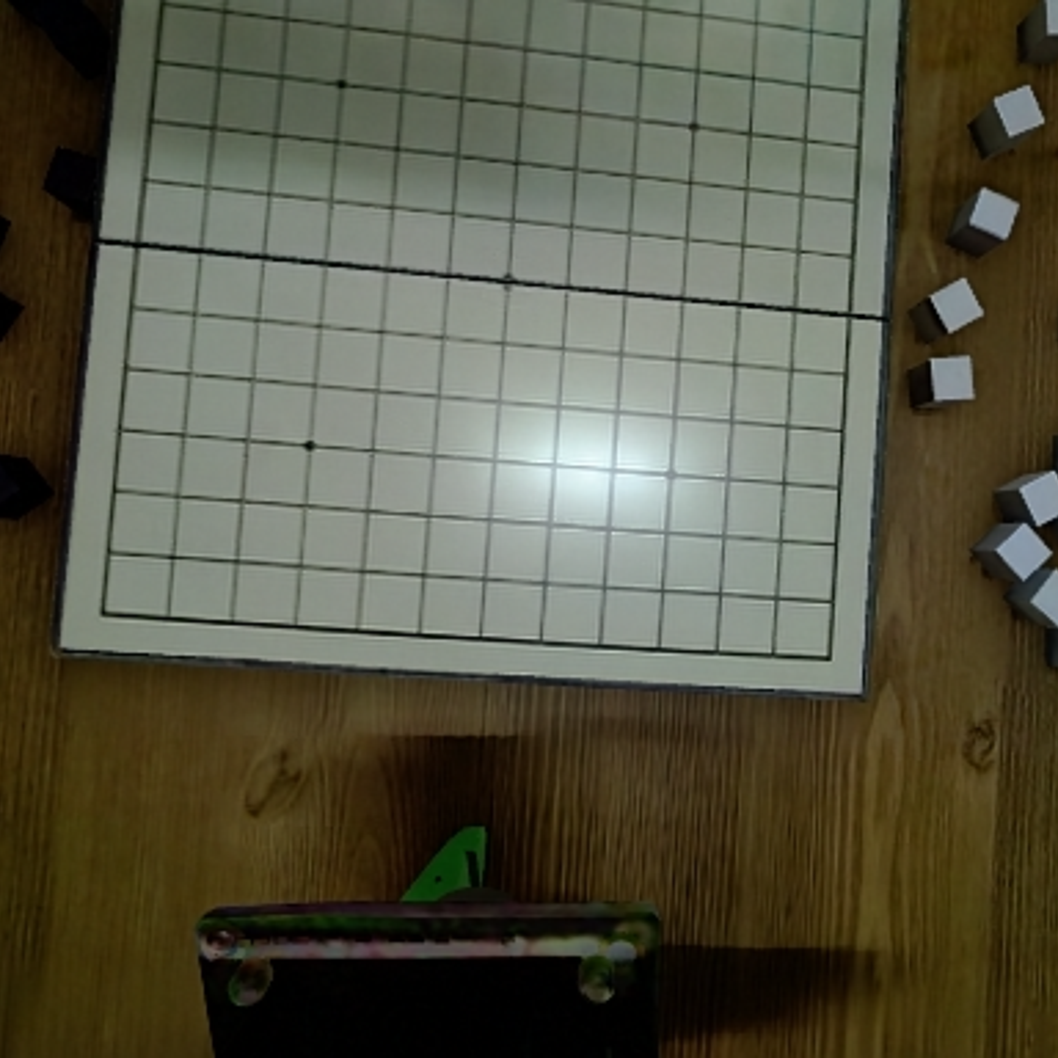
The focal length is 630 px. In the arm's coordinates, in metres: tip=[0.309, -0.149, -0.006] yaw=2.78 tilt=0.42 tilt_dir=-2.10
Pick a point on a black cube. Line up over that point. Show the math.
Black cube: at (1, 483)
Going straight down, the gripper lands at: (549, 785)
Offset right in the picture ≈ -0.125 m
Offset up in the picture ≈ 0.076 m
Picture right, in the arm's axes = (cos(yaw), sin(yaw)) = (cos(2.78), sin(2.78)) = (-0.935, 0.354)
Picture up, in the arm's axes = (-sin(yaw), cos(yaw)) = (-0.354, -0.935)
Move = offset right × picture right + offset up × picture up = -0.125 × (-0.935, 0.354) + 0.076 × (-0.354, -0.935) = (0.090, -0.115) m
Target = tip + move = (0.309, -0.149) + (0.090, -0.115) = (0.399, -0.264) m
Length of the move = √(0.090² + (-0.115)²) = 0.146 m
Lined up already (within 0.02 m)? 0.146 ≥ 0.02, so no
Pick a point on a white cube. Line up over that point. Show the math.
White cube: at (982, 216)
Going straight down, the gripper lands at: (549, 785)
Offset right in the picture ≈ 0.112 m
Offset up in the picture ≈ 0.147 m
Picture right, in the arm's axes = (cos(yaw), sin(yaw)) = (cos(2.78), sin(2.78)) = (-0.935, 0.354)
Picture up, in the arm's axes = (-sin(yaw), cos(yaw)) = (-0.354, -0.935)
Move = offset right × picture right + offset up × picture up = 0.112 × (-0.935, 0.354) + 0.147 × (-0.354, -0.935) = (-0.157, -0.098) m
Target = tip + move = (0.309, -0.149) + (-0.157, -0.098) = (0.152, -0.247) m
Length of the move = √((-0.157)² + (-0.098)²) = 0.185 m
Lined up already (within 0.02 m)? 0.185 ≥ 0.02, so no
